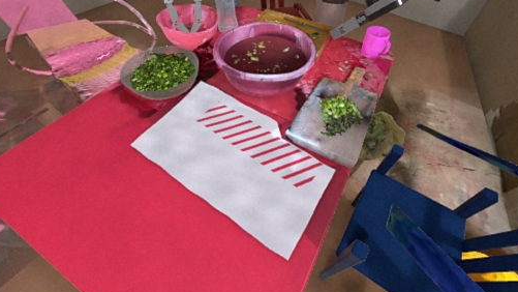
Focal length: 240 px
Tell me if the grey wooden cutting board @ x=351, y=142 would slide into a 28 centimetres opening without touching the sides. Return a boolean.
True
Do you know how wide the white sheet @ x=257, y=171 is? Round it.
30 centimetres
